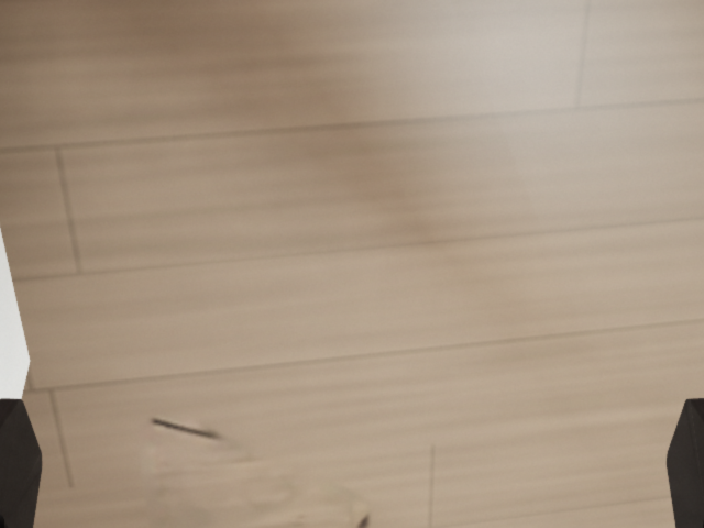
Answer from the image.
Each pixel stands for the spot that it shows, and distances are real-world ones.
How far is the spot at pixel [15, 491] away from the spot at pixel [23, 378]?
~117.6 cm

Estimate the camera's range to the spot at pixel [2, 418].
~12.2 cm

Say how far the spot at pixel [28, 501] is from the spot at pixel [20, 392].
~114.8 cm

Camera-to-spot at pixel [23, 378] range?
~123.3 cm

